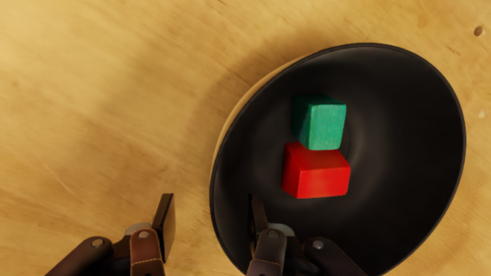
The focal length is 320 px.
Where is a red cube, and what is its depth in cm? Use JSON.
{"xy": [311, 171], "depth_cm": 22.1}
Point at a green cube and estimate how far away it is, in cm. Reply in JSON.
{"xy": [321, 121], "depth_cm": 21.1}
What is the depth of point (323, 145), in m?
0.217
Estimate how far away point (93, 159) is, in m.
0.228
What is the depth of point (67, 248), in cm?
24.6
